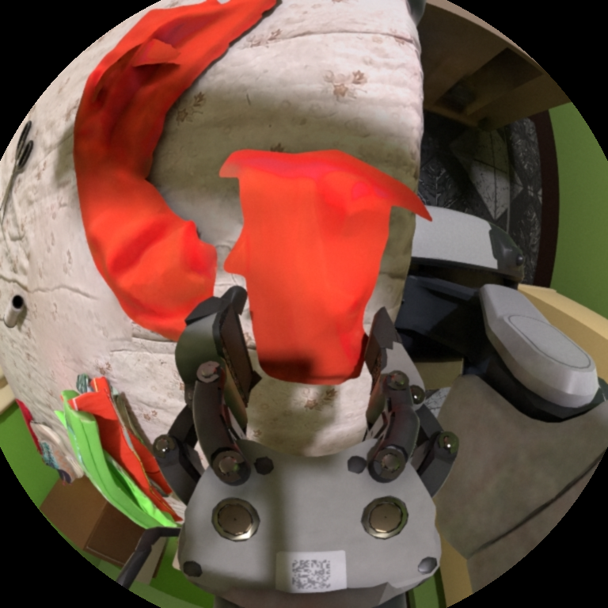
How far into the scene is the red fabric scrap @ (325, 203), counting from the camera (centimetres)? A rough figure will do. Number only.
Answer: 11
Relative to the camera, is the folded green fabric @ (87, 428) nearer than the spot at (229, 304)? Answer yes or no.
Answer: no
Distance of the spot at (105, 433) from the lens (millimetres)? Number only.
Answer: 199
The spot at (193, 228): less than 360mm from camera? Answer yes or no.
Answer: yes
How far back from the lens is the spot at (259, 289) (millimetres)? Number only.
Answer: 121
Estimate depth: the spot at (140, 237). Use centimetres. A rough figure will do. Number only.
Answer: 16
